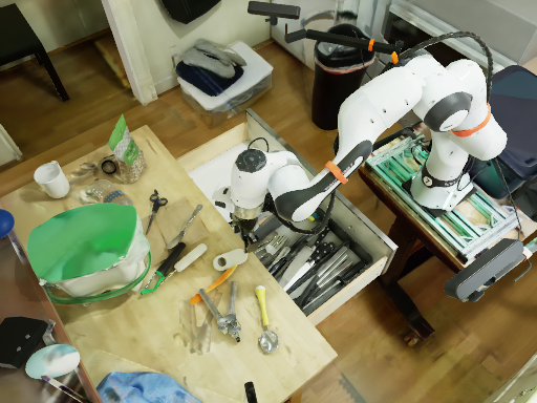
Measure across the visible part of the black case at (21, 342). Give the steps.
Real size: about 11.1 cm
Edge pixels: (18, 369), (25, 317)
Size in pixels = sqrt((25 - 18)^2 + (369 - 317)^2) = 52 px
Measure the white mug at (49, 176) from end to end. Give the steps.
Real size: about 11.5 cm
Edge pixels: (43, 164), (59, 197)
Size in pixels = sqrt((59 - 43)^2 + (197 - 164)^2) = 37 px
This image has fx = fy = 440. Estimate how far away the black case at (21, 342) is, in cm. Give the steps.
Distance from the camera = focal length * real size / size in pixels = 440 * 11.1 / 52 = 93.9 cm
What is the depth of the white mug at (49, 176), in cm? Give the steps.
Distance from the camera = focal length * real size / size in pixels = 440 * 11.5 / 37 = 136.8 cm
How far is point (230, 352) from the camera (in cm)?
114.1
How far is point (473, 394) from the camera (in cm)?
190.2
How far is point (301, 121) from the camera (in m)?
2.872
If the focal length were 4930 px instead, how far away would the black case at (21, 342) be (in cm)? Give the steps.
Distance from the camera = focal length * real size / size in pixels = 4930 * 11.1 / 52 = 1052.4 cm
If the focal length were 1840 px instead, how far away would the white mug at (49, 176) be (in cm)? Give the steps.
Distance from the camera = focal length * real size / size in pixels = 1840 * 11.5 / 37 = 571.9 cm
